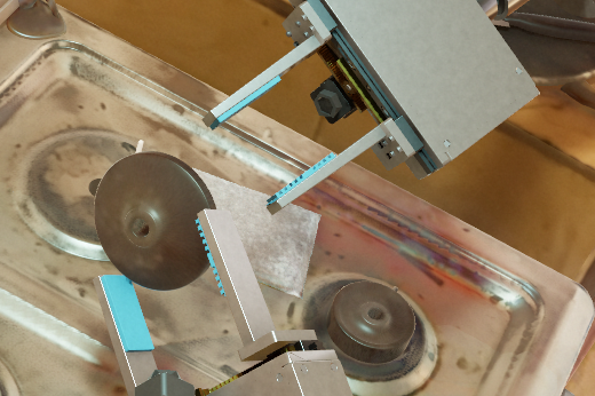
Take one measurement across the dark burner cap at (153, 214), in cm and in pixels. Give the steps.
True span ≈ 8.0 cm
Edge pixels: (146, 288), (160, 152)
Span in pixels = √((160 − 146)² + (288 − 152)²) = 137 px
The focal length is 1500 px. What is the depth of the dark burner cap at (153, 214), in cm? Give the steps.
Depth = focal length × true span ÷ span in pixels = 1500 × 8.0 ÷ 137 = 87.6 cm
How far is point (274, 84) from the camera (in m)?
0.876
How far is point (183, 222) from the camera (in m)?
0.823
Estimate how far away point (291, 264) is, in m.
1.117
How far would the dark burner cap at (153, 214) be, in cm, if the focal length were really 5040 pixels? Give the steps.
Depth = focal length × true span ÷ span in pixels = 5040 × 8.0 ÷ 137 = 294.3 cm
